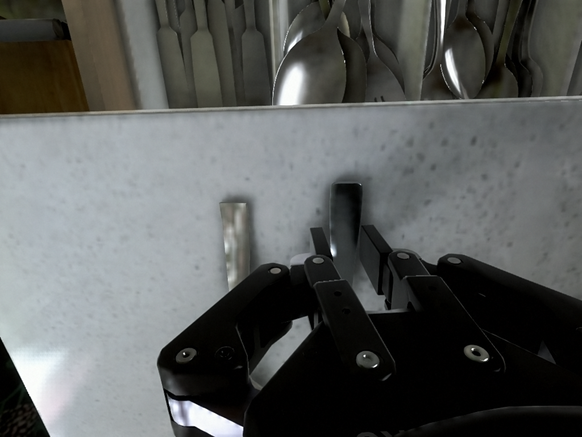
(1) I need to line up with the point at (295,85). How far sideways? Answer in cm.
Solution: Probably 2.1 centimeters to the left.
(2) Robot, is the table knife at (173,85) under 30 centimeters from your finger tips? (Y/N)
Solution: Y.
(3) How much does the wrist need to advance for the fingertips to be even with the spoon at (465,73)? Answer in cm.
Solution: 14.4 centimeters along the approach axis.
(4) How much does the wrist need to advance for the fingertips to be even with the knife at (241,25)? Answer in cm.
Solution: 16.4 centimeters more.
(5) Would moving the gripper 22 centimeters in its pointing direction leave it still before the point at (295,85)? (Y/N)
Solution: N.
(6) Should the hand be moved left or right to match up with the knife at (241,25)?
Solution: Easy: left.
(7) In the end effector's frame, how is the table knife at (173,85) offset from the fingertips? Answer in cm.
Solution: The gripper should go 13.6 centimeters to the left, 9.1 centimeters up and 16.8 centimeters forward.
